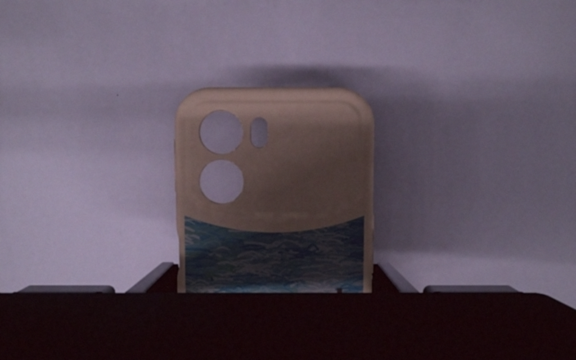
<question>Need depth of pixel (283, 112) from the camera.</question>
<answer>The camera is 183 mm from pixel (283, 112).</answer>
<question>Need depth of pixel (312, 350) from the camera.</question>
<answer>The camera is 81 mm from pixel (312, 350).</answer>
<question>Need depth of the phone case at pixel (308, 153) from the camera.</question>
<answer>The camera is 184 mm from the phone case at pixel (308, 153).</answer>
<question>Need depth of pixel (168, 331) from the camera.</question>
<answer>The camera is 90 mm from pixel (168, 331).</answer>
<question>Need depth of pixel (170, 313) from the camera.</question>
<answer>The camera is 100 mm from pixel (170, 313).</answer>
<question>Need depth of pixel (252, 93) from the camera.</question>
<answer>The camera is 184 mm from pixel (252, 93).</answer>
